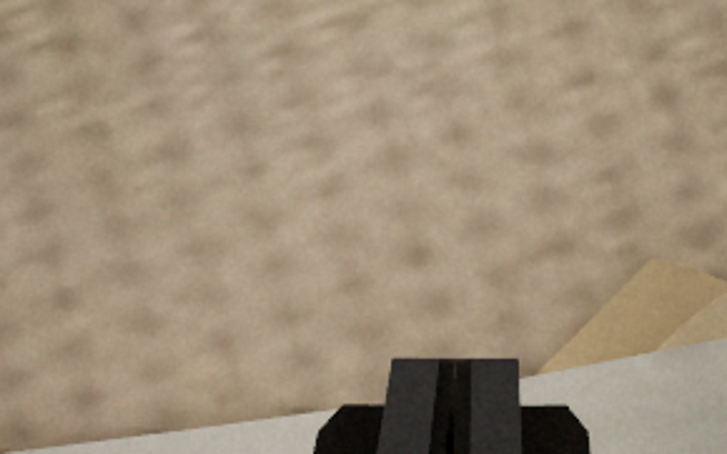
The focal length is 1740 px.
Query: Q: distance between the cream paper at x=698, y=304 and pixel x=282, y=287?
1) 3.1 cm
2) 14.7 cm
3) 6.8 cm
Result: 3)
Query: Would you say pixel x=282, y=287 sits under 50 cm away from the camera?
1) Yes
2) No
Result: 1)
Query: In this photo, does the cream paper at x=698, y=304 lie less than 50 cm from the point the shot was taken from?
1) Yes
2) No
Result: 1)
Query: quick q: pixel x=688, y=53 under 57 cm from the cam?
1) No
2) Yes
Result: 2)
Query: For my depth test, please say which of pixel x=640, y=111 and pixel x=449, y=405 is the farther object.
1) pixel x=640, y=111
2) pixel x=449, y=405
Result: 1)
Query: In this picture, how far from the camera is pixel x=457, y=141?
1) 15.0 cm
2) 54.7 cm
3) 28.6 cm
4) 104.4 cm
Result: 3)
